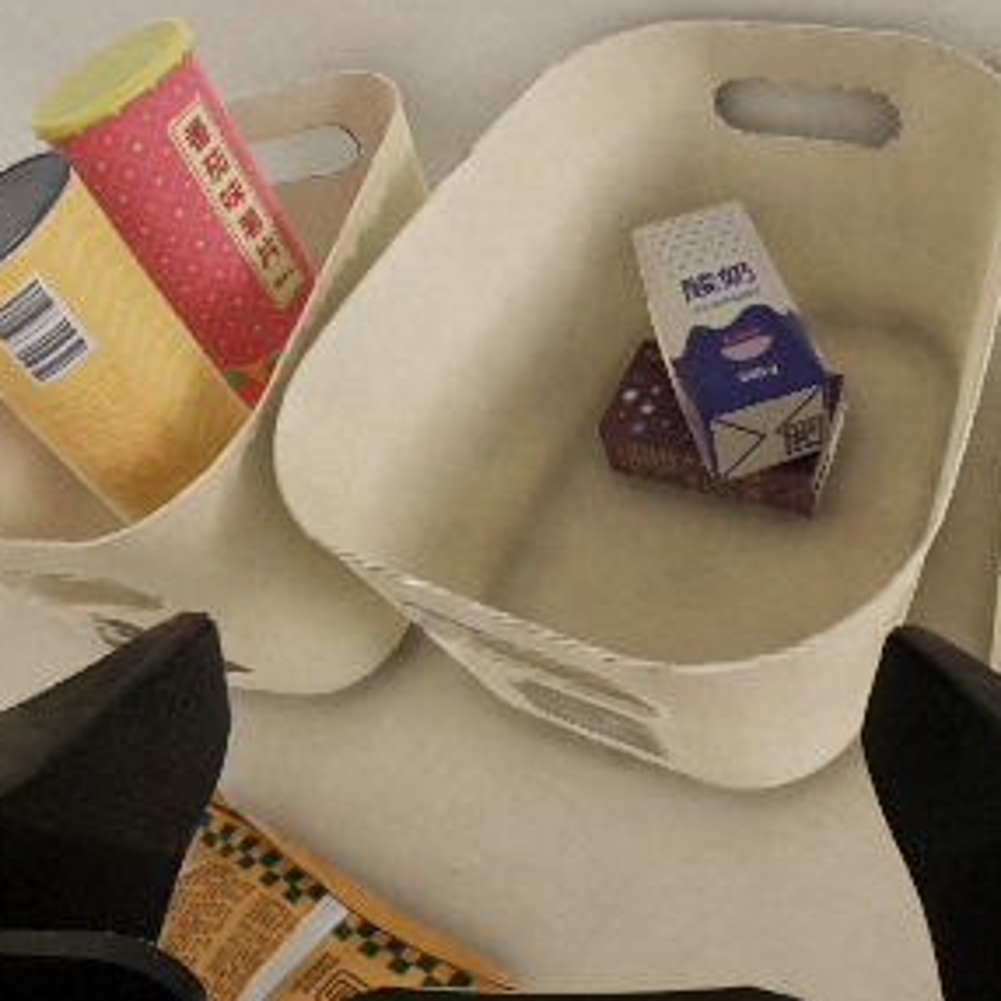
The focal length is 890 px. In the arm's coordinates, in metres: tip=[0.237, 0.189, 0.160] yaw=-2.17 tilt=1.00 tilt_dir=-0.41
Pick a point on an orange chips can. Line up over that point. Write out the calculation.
Orange chips can: pixel (43, 316)
Where the gripper would land: (702, 877)
Offset right in the picture ≈ -0.160 m
Offset up in the picture ≈ 0.116 m
Picture right, in the arm's axes = (cos(yaw), sin(yaw)) = (cos(-2.17), sin(-2.17)) = (-0.564, -0.826)
Picture up, in the arm's axes = (-sin(yaw), cos(yaw)) = (0.826, -0.564)
Move = offset right × picture right + offset up × picture up = -0.160 × (-0.564, -0.826) + 0.116 × (0.826, -0.564) = (0.186, 0.067) m
Target = tip + move = (0.237, 0.189) + (0.186, 0.067) = (0.423, 0.256) m
Length of the move = √(0.186² + 0.067²) = 0.198 m
Lined up already (within 0.02 m)? 0.198 ≥ 0.02, so no
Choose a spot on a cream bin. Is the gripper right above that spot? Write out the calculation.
Cream bin: pixel (589, 631)
Where the gripper would land: (702, 877)
Offset right in the picture ≈ -0.038 m
Offset up in the picture ≈ 0.094 m
Picture right, in the arm's axes = (cos(yaw), sin(yaw)) = (cos(-2.17), sin(-2.17)) = (-0.564, -0.826)
Picture up, in the arm's axes = (-sin(yaw), cos(yaw)) = (0.826, -0.564)
Move = offset right × picture right + offset up × picture up = -0.038 × (-0.564, -0.826) + 0.094 × (0.826, -0.564) = (0.099, -0.022) m
Target = tip + move = (0.237, 0.189) + (0.099, -0.022) = (0.336, 0.167) m
Length of the move = √(0.099² + (-0.022)²) = 0.101 m
Lined up (within 0.02 m)? 0.101 ≥ 0.02, so no
